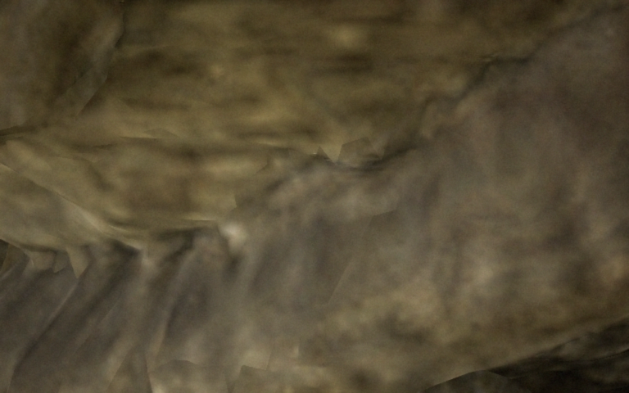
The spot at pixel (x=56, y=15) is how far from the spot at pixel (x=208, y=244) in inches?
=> 2 inches.
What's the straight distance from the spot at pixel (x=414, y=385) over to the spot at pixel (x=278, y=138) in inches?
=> 1 inch.
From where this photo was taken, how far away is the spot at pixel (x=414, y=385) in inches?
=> 2 inches.
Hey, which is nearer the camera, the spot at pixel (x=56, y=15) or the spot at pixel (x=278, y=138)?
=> The spot at pixel (x=56, y=15).
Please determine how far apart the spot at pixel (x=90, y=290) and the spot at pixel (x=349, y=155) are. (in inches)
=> 2 inches.
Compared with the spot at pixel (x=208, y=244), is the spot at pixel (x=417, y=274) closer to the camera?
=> Yep.
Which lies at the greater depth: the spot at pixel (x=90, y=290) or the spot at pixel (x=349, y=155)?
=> The spot at pixel (x=90, y=290).
